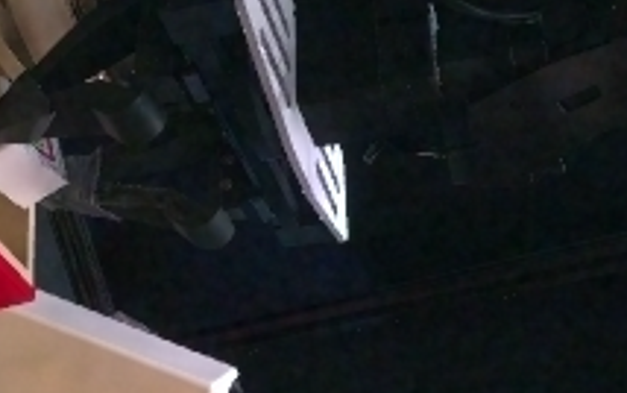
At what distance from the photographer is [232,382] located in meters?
0.544

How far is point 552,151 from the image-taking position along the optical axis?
0.312 meters

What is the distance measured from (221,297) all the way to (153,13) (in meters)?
0.463

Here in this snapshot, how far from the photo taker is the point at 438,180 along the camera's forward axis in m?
0.723

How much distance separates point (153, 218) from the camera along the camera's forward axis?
37.2cm

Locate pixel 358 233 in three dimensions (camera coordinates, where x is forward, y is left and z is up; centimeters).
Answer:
(75.7, -3.3, -2.7)

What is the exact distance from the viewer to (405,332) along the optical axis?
2.510 ft

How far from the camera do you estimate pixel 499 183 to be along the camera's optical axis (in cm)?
32.0

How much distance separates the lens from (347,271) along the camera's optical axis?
76.9 cm

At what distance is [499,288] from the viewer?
69.7cm

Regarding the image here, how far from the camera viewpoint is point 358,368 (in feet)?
2.546

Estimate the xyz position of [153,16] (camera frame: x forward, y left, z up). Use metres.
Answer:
(0.312, 0.052, 0.059)

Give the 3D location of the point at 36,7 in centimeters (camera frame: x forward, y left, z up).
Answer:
(38.3, 11.3, 7.8)
